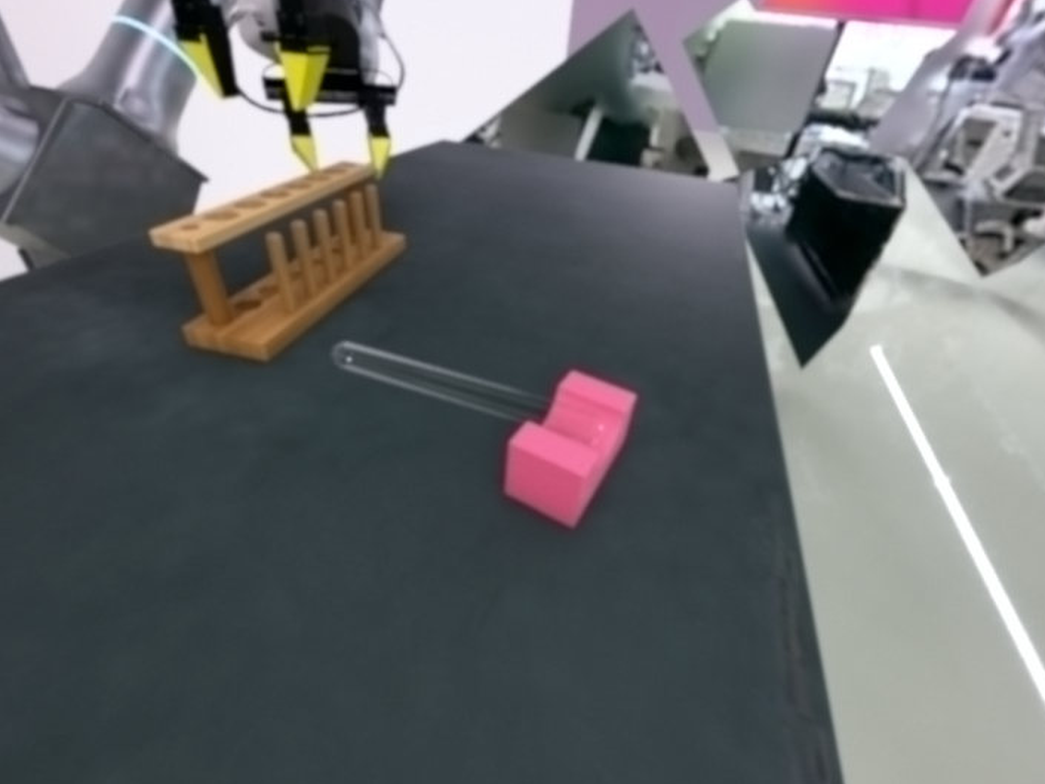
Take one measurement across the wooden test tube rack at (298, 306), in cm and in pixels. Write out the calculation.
Physical span ≈ 12.0 cm
Edges: (259, 189), (309, 327)
Span in the image = √((309 - 259)² + (327 - 189)²) = 147 px
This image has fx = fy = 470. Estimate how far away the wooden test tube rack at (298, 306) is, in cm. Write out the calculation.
Depth = focal length × physical span / span in the image = 470 × 12.0 / 147 = 38.4 cm
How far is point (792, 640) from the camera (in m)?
0.207
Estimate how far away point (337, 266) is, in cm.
44.5
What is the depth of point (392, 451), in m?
0.278
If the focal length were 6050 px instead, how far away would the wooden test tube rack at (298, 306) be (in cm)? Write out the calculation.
Depth = focal length × physical span / span in the image = 6050 × 12.0 / 147 = 493.9 cm
